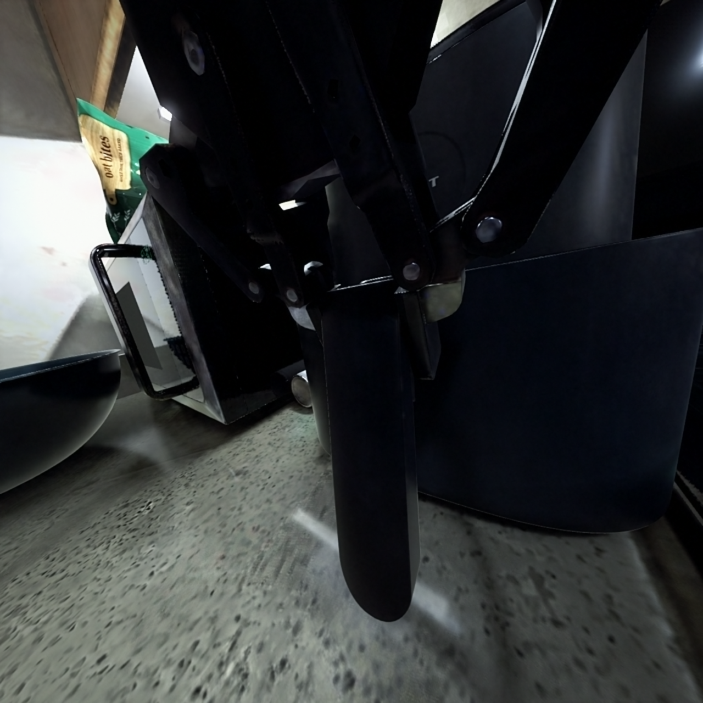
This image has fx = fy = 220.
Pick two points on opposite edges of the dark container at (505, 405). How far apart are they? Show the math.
Real size ≈ 15.7 cm
Edges: (331, 459), (690, 394)
Apparent size = √((690 - 331)² + (459 - 394)²) = 365 px
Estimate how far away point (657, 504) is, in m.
0.11
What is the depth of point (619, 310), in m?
0.09
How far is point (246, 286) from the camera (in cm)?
9.2
